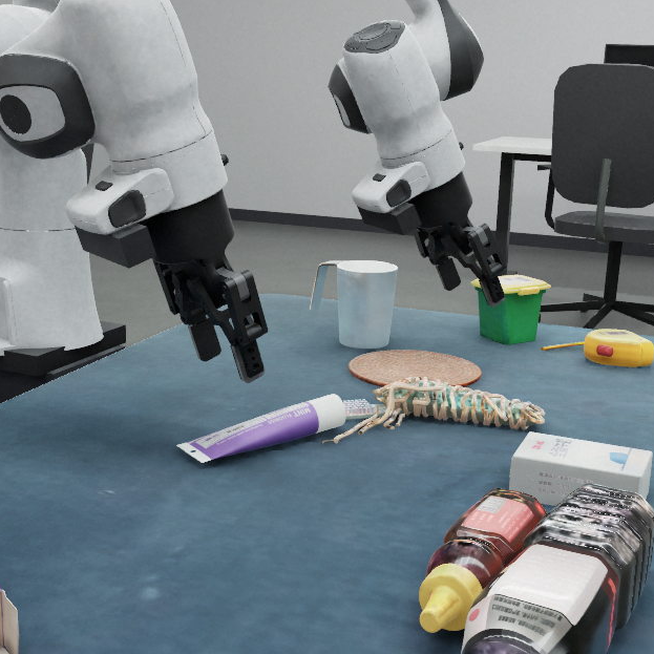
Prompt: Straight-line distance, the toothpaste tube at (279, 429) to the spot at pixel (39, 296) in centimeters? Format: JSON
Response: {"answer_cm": 39.1}

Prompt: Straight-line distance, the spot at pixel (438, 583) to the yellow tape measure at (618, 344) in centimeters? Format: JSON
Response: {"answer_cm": 69.4}

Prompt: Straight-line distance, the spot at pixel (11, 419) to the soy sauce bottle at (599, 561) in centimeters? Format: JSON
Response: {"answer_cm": 62.4}

